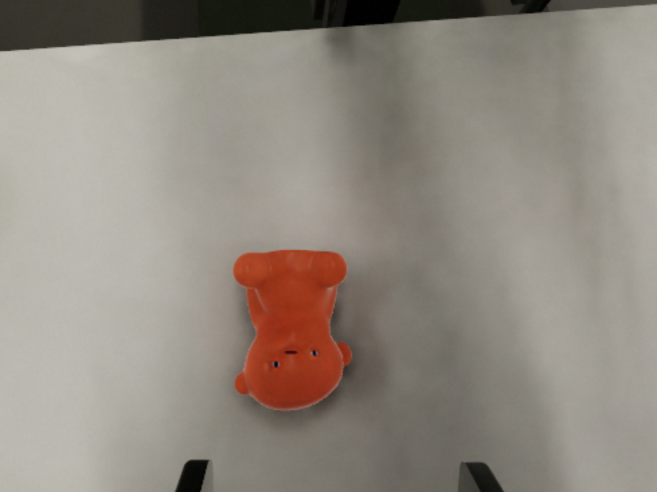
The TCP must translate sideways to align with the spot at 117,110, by 5.0 inches left.
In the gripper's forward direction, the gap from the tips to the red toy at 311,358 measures 3.4 inches.
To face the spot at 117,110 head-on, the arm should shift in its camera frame up.
